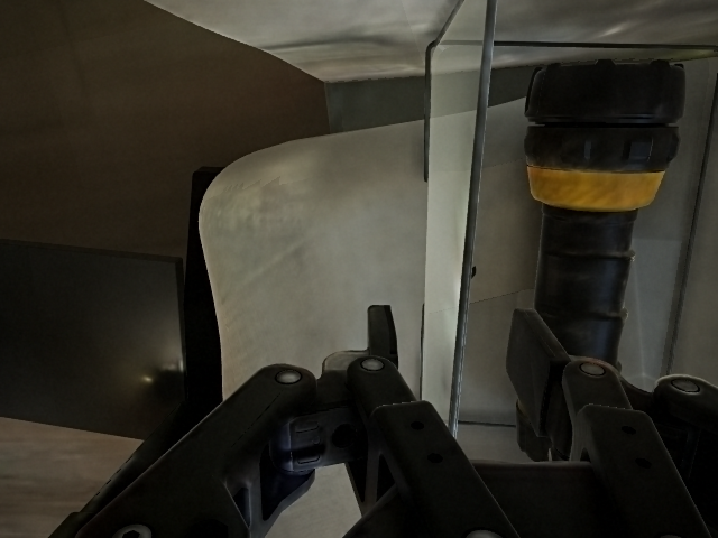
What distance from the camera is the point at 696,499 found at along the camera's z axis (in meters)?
0.12

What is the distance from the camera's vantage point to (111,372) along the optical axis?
0.72 metres

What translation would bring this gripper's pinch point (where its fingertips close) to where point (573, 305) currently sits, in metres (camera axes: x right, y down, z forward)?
(0.076, -0.002, 0.088)

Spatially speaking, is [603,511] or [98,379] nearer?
[603,511]

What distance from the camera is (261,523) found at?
4.17 inches

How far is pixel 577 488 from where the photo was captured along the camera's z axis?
90 millimetres

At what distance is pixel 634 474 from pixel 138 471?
0.57m

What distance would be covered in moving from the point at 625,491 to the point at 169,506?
0.223 ft

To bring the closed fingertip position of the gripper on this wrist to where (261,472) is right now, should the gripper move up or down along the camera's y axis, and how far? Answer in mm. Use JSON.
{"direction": "down", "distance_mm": 26}

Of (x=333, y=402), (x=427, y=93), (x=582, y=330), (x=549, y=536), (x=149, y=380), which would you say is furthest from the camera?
(x=149, y=380)

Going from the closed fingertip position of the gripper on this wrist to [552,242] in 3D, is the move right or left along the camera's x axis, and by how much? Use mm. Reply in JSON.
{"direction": "right", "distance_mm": 67}

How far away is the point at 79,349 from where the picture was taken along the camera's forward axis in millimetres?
713

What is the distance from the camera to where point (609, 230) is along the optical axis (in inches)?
9.71

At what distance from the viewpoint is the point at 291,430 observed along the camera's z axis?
0.375 feet

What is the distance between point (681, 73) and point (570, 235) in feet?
0.26

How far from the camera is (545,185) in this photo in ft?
0.82

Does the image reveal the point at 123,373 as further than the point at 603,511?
Yes

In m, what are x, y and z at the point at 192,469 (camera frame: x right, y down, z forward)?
(-0.027, 0.033, 0.088)

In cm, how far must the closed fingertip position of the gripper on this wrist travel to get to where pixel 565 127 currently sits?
12.0

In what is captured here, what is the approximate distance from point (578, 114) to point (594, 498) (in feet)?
0.59

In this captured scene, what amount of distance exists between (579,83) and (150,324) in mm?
596

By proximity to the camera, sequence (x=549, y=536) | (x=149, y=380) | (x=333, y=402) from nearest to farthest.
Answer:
(x=549, y=536) < (x=333, y=402) < (x=149, y=380)

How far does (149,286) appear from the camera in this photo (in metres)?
0.66

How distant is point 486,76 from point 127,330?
63.2 centimetres

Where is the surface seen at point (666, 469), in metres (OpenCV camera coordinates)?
(0.049, 0.032, 0.085)

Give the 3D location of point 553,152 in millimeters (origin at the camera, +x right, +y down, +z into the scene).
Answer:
(87, -52, 240)
